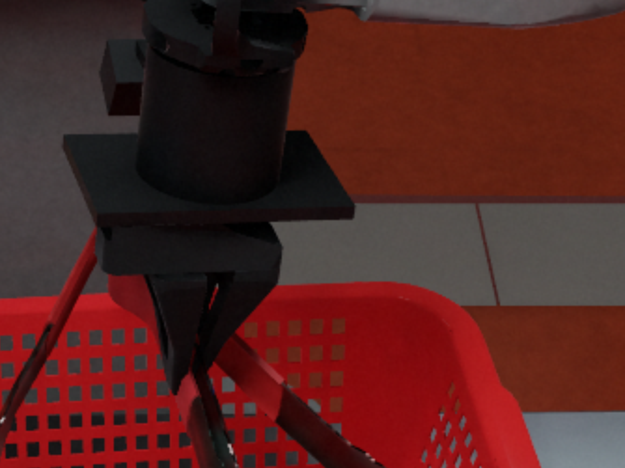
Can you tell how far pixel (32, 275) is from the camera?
1.19 meters.

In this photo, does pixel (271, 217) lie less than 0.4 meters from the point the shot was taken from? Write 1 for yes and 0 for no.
0

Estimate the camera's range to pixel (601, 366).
2.40 meters.

